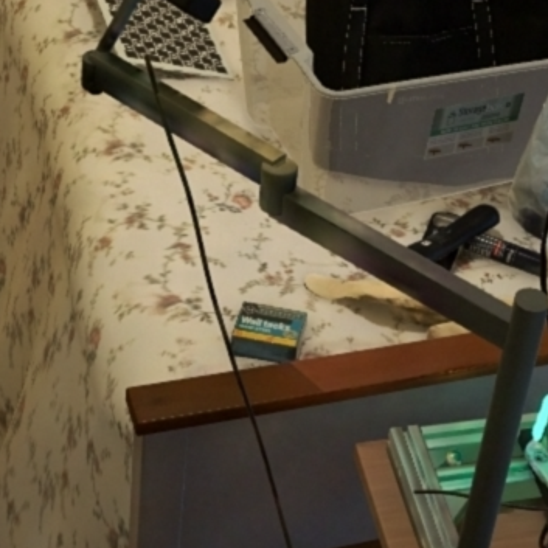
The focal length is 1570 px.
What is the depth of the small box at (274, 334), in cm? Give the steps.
Physical size ≈ 9.2 cm
Edges: (234, 327), (302, 340)
Size in the image = √((302 - 234)² + (340 - 327)²) = 69 px
Distance from the camera = focal length · physical size / size in the image = 1570 · 9.2 / 69 = 209.3 cm
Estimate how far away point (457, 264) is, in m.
2.340
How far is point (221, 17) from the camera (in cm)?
278.4
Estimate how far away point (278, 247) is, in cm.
228.1
